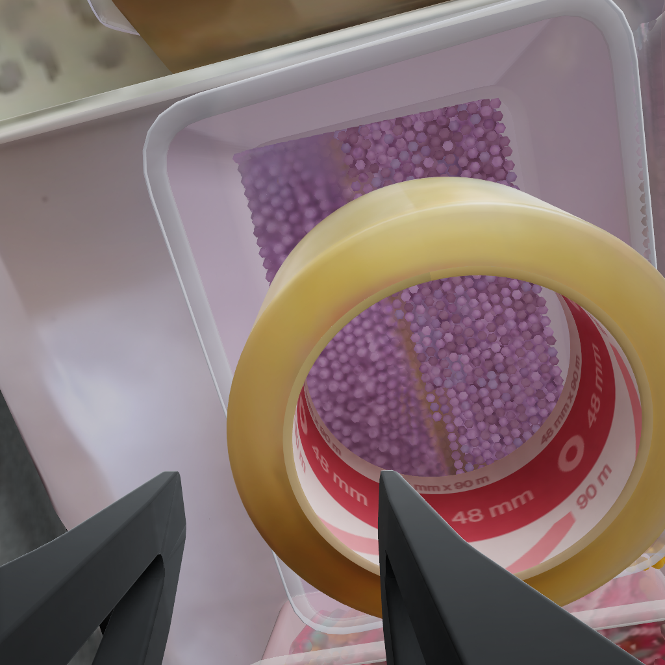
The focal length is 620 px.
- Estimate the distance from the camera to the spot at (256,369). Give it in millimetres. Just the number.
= 127
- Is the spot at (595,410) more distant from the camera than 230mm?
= no
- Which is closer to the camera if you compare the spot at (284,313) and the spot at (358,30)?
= spot at (284,313)
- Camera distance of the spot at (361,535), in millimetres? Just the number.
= 151
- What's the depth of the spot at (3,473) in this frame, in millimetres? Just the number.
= 288
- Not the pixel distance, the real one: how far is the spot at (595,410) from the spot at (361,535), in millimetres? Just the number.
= 66
